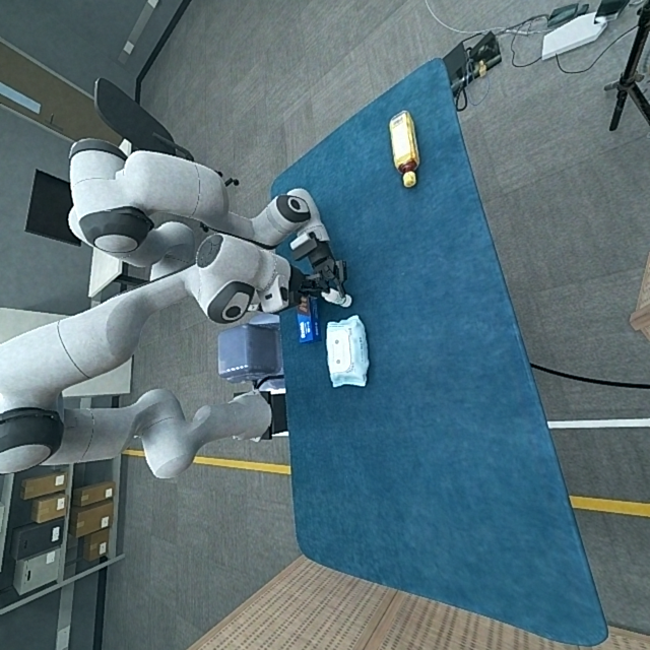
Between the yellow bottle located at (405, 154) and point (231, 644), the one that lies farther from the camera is point (231, 644).
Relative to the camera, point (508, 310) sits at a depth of 62 cm.
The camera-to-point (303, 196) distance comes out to 80 cm.
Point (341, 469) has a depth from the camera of 81 cm.
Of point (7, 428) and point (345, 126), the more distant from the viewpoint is point (345, 126).
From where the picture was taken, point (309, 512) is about 85 cm away.
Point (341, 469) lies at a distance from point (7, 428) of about 71 cm.
